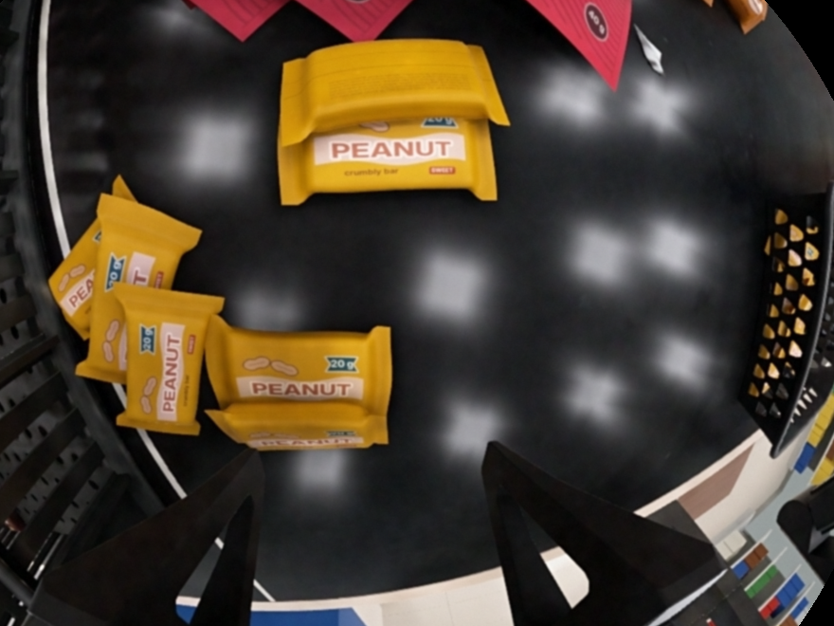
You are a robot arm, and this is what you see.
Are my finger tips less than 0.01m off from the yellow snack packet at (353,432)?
Nope.
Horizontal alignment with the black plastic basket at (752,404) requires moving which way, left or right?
Right.
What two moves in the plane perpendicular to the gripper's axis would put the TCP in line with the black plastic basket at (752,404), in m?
Right by 0.293m / down by 0.036m.
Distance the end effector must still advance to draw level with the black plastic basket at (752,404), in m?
0.025m.
